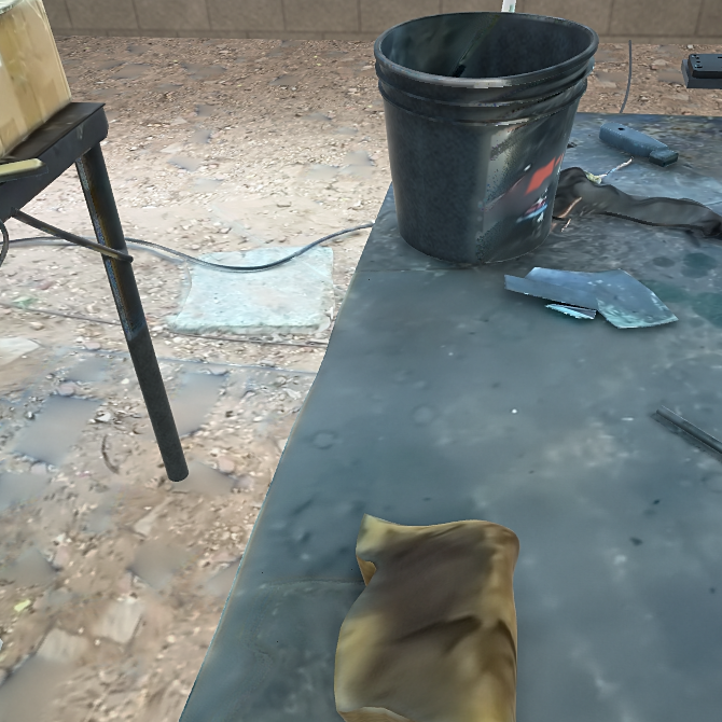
### Please report the distance between the lens and the brown yellow sponge at (x=443, y=614). Measure in cm.
36.5 centimetres

### Of point (x=399, y=696) and the black bucket at (x=441, y=87), is the latter farther from the camera? (Y/N)
Y

### Estimate how far from the lens the blue-grey tapered bar at (x=661, y=154) is. Measure in cm.
85.4 centimetres

